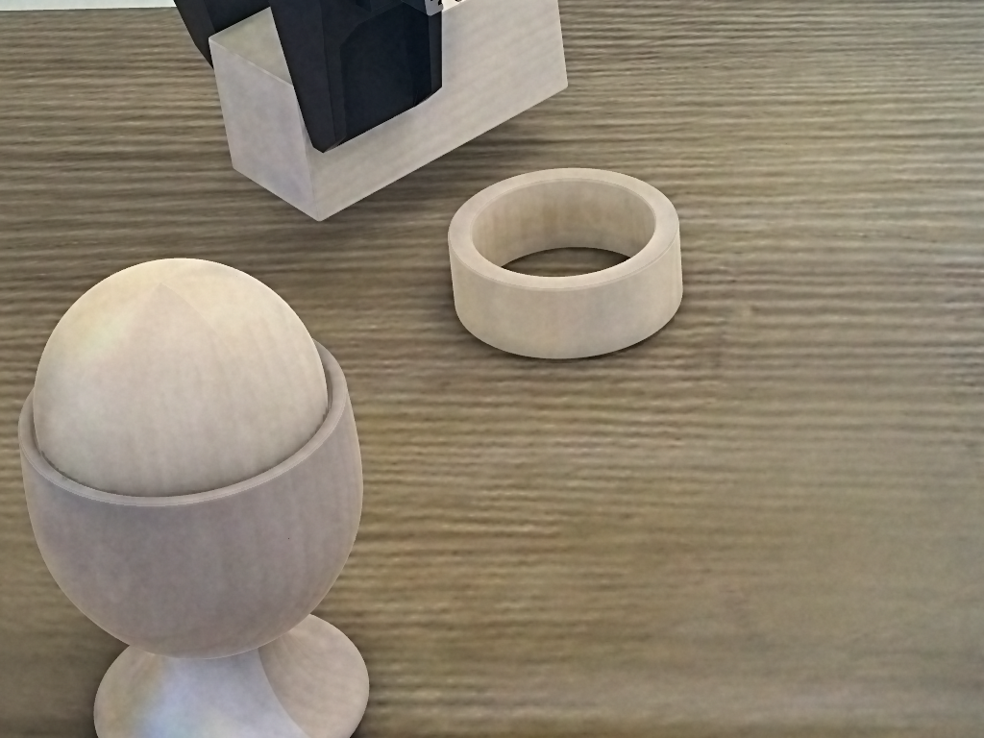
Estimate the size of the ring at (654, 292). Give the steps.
True size ≈ 4.1 cm
Edge pixels: (451, 270), (681, 256)
Size in the image = sqrt((681 - 451)^2 + (270 - 256)^2) = 230 px
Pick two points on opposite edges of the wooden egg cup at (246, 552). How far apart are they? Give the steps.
True size ≈ 4.4 cm
Edge pixels: (59, 586), (356, 533)
Size in the image = sqrt((356 - 59)^2 + (586 - 533)^2) = 302 px
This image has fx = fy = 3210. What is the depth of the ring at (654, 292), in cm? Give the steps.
Depth = focal length * true size / size in the image = 3210 * 4.1 / 230 = 57.2 cm
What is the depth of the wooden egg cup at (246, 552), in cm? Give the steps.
Depth = focal length * true size / size in the image = 3210 * 4.4 / 302 = 46.8 cm
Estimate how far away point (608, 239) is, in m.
0.596
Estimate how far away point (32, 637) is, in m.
0.518
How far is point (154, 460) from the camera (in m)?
0.446
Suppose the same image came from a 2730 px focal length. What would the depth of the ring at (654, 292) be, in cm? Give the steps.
Depth = focal length * true size / size in the image = 2730 * 4.1 / 230 = 48.7 cm
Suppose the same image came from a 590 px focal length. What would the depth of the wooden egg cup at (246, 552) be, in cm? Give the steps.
Depth = focal length * true size / size in the image = 590 * 4.4 / 302 = 8.6 cm
